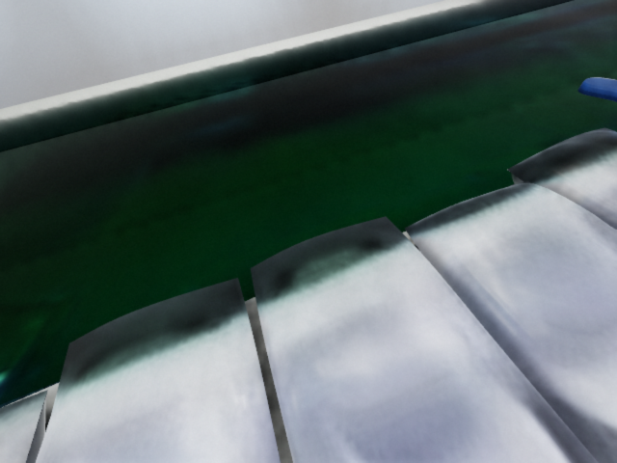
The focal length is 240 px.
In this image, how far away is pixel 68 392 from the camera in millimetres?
66

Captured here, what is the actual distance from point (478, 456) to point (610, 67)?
16.70 inches

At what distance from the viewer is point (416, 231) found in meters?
0.093

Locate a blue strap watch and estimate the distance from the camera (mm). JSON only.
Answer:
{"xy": [598, 89], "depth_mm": 147}

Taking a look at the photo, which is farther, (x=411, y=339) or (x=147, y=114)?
(x=147, y=114)

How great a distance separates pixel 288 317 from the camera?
0.232ft

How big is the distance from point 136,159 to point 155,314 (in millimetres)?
265

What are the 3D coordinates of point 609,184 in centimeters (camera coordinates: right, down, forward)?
(10.9, -1.7, 8.7)

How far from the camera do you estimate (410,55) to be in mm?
391

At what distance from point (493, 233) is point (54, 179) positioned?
0.393 meters

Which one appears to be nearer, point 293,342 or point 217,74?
point 293,342

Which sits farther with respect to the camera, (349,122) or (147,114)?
(147,114)

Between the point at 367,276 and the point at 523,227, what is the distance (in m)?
0.056

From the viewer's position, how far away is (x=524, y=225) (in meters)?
0.081

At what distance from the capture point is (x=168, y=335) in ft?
0.232

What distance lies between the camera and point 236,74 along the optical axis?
17.99 inches

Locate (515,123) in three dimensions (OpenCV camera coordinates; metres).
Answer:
(0.181, -0.094, 0.211)

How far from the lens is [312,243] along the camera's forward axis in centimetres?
8.8
